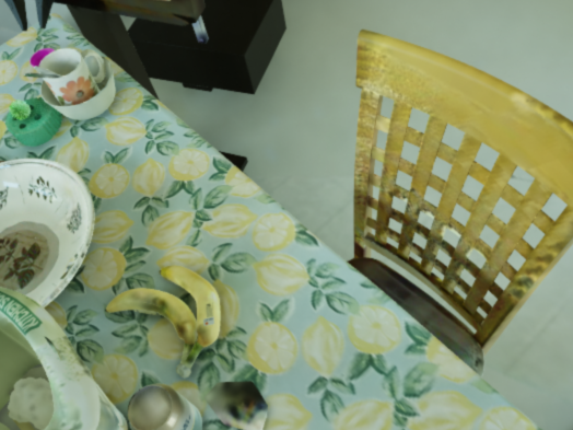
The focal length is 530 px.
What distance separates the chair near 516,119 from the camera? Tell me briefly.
Approximately 716 mm.
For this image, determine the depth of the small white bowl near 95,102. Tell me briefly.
The small white bowl near 95,102 sits about 1025 mm away.
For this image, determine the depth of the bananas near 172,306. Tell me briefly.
Somewhere near 793 mm.
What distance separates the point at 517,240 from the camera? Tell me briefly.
Maybe 799 mm.
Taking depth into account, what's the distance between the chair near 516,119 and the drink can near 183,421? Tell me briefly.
That's roughly 580 mm.
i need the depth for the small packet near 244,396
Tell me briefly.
Close to 742 mm.
